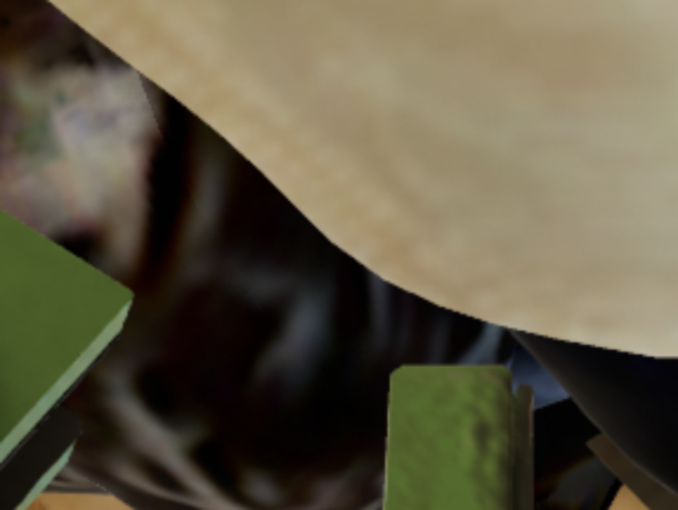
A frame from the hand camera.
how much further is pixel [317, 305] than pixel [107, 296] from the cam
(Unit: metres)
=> 0.144m.
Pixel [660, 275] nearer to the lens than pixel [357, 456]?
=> Yes.
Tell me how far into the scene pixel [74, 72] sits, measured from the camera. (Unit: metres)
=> 0.301m.
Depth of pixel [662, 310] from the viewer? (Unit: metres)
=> 0.277m.
